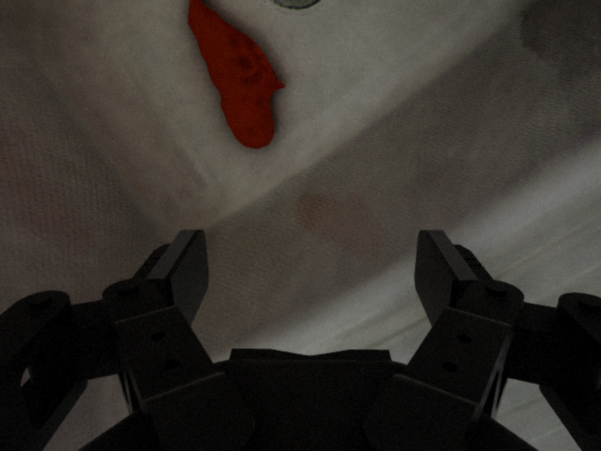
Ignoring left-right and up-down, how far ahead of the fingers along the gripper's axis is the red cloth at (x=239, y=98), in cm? 23.4 cm
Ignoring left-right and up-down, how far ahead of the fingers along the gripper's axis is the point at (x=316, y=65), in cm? 26.0 cm
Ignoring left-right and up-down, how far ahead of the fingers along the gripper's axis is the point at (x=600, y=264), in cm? 4.5 cm
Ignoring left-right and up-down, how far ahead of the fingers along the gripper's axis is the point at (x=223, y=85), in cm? 23.6 cm
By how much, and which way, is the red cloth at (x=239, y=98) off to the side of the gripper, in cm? Left 5.8 cm
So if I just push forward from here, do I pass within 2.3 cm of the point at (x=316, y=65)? No
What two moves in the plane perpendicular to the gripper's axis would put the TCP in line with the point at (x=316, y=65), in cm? Right 0.4 cm, up 5.1 cm
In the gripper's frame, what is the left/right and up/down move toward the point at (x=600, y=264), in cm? Right 12.9 cm, down 2.4 cm
